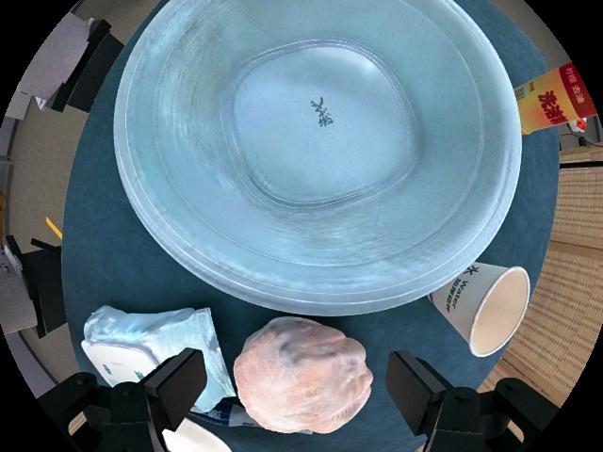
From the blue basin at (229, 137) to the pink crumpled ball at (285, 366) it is 18.0cm.
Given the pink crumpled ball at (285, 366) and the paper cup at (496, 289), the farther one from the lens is the paper cup.
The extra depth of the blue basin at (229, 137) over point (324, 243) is 3.4cm.
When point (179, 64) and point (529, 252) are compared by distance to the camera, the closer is point (179, 64).
